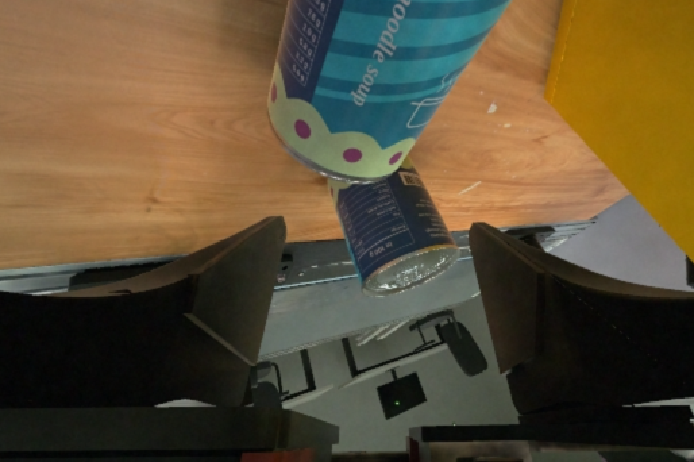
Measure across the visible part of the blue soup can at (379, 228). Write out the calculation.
Physical span: about 7.9 cm
Edges: (345, 240), (438, 210)
Apparent span = sqrt((438 - 345)^2 + (240 - 210)^2) = 98 px
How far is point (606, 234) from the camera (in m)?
0.824
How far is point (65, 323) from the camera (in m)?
0.049
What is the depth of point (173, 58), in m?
0.165
